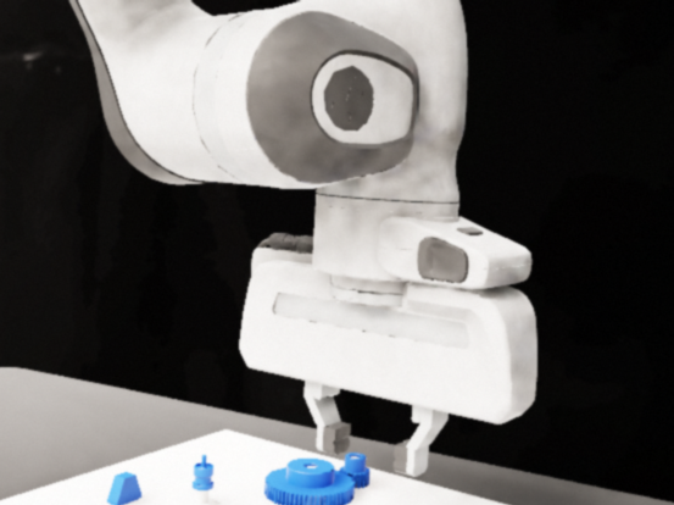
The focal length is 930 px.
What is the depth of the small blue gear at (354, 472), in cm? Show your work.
Real size ≈ 2.5 cm
Edge pixels: (349, 453), (359, 487)
Apparent size = √((359 − 349)² + (487 − 453)²) = 35 px
Depth = focal length × real size ÷ apparent size = 930 × 2.5 ÷ 35 = 66.4 cm
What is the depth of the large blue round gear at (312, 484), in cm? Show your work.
Real size ≈ 6.2 cm
Edge pixels: (264, 484), (354, 484)
Apparent size = 354 − 264 = 90 px
Depth = focal length × real size ÷ apparent size = 930 × 6.2 ÷ 90 = 64.1 cm
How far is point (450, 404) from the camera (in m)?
0.53
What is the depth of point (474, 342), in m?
0.52
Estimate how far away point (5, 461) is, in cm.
69.2
